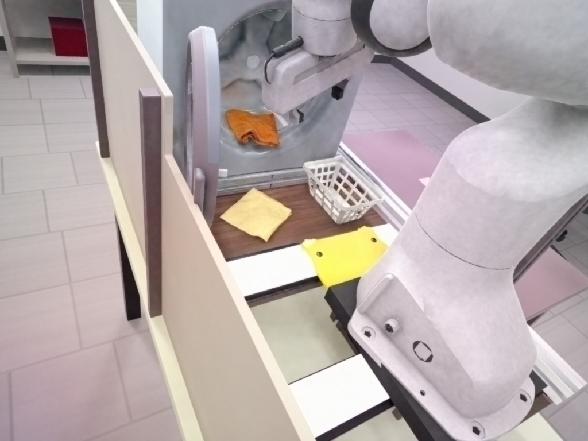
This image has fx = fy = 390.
How far does the orange cloth at pixel column 240, row 118 sit from the white plastic basket at pixel column 337, row 202, in mm? Use a full sentence.
=> The 3D distance between the white plastic basket at pixel column 337, row 202 and the orange cloth at pixel column 240, row 118 comes to 248 mm.
Next, the distance between the surface at column 258, row 245 and the yellow cloth at pixel column 247, row 214. Answer in mm. Use a full sentence.
=> As the crow flies, the surface at column 258, row 245 to the yellow cloth at pixel column 247, row 214 is 75 mm.
Would you say the surface at column 512, row 380 lies more than 630 mm from where the camera is?
=> No
